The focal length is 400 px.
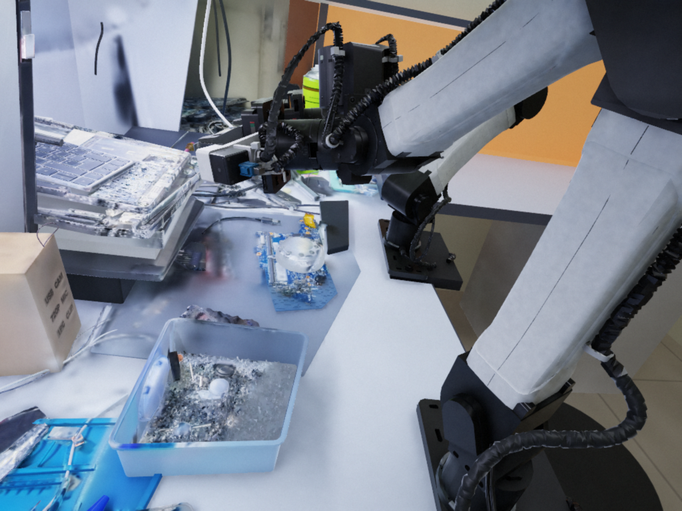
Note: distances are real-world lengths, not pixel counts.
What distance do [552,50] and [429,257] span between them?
0.539 metres

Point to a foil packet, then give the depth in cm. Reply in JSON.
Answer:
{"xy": [15, 448], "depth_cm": 34.8}

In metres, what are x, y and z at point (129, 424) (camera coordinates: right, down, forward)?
(-0.185, 0.148, 0.350)

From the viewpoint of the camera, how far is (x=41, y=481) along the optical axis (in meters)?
0.331

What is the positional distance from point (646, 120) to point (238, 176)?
31.5 cm

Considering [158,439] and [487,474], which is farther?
[158,439]

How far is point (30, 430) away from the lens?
1.194 ft

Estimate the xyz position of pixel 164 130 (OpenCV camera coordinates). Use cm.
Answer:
(-47.3, -33.6, 107.5)

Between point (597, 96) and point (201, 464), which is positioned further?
point (201, 464)

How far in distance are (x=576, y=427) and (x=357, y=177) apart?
713 millimetres

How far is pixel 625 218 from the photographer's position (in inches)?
8.16

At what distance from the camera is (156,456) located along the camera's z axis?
0.335 meters

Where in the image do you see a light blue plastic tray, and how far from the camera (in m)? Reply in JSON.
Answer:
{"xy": [142, 459], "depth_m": 0.335}

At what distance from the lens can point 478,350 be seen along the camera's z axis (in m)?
0.297

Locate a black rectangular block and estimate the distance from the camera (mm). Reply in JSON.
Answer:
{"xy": [336, 242], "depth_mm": 741}

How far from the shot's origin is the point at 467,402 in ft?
0.991

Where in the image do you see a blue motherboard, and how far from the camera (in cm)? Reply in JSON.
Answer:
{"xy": [313, 295], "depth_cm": 60.4}

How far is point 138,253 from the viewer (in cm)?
52.6

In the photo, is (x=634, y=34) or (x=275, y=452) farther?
(x=275, y=452)

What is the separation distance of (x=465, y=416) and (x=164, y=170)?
1.716ft

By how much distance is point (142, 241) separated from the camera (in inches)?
19.76
